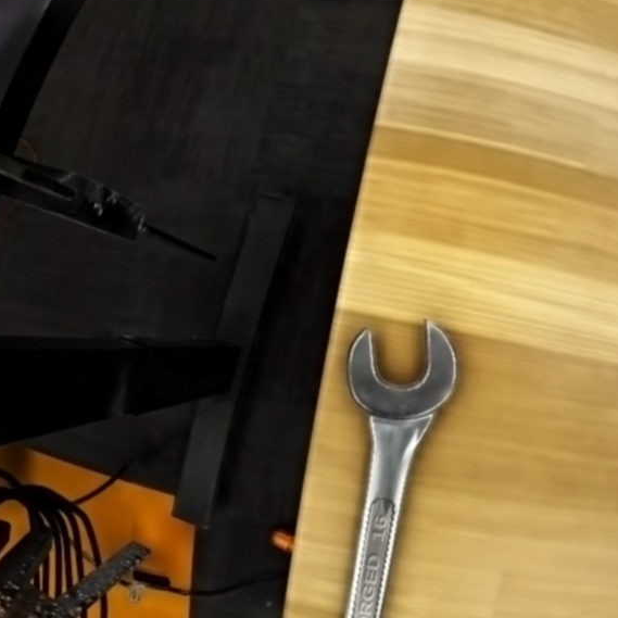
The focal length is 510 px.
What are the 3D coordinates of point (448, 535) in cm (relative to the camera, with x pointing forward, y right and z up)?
(15.9, 4.6, -7.8)

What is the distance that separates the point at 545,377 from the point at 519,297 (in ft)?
0.094

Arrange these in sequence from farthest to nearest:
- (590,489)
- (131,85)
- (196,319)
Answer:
(131,85)
(196,319)
(590,489)

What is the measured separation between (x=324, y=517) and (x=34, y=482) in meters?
1.098

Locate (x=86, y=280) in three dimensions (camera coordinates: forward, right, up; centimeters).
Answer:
(100.9, -46.5, 6.4)

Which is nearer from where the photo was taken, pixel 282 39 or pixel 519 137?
pixel 519 137

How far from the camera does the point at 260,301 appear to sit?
0.868 meters

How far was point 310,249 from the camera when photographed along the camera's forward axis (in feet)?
3.055

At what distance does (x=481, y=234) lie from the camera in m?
0.164

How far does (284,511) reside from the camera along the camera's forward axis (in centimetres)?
91.0

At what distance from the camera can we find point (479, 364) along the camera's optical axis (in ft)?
0.530

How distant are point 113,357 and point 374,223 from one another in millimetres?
375

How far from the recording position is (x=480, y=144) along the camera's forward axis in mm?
166

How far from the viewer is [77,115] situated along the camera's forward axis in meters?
1.045

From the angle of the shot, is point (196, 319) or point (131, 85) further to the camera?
point (131, 85)

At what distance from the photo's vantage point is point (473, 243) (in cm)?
16.4

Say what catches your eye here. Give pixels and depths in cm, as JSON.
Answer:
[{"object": "silver wrench", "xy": [411, 408], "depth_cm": 15.7}]

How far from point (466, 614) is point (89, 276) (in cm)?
101.0
